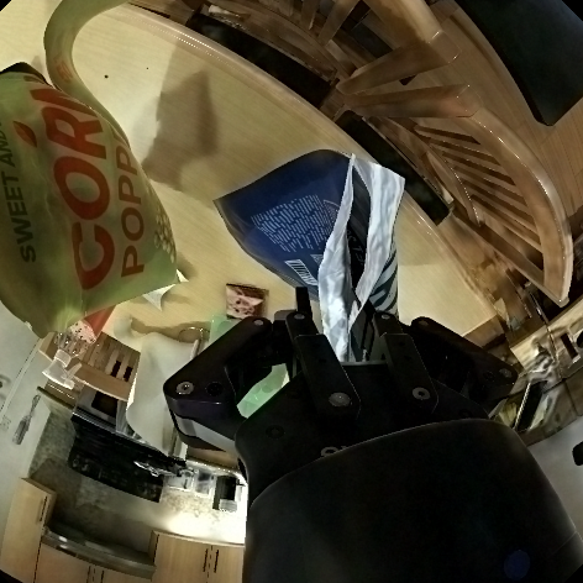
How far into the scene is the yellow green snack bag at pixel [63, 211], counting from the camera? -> 101 millimeters
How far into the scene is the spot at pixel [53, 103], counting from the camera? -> 94 millimeters
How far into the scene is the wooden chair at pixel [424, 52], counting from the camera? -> 172 millimeters
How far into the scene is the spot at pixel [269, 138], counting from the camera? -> 323 millimeters
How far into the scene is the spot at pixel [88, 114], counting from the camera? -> 124 millimeters
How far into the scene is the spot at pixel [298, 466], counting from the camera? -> 58 millimeters
